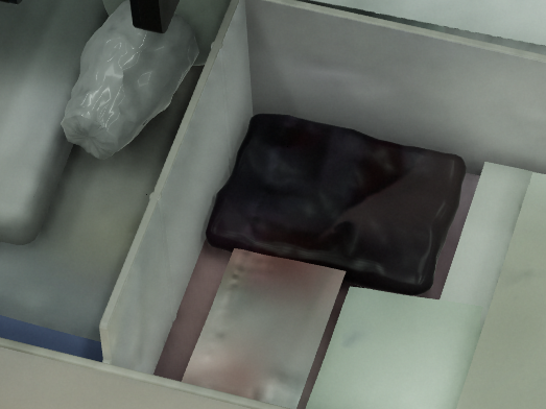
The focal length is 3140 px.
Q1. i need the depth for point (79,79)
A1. 699mm from the camera.

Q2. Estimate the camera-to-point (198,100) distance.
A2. Somewhere near 657mm.

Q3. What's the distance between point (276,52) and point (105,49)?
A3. About 39mm, straight-line.

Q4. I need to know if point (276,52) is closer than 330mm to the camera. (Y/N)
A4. N.

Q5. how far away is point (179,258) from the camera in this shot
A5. It's roughly 672mm from the lens.

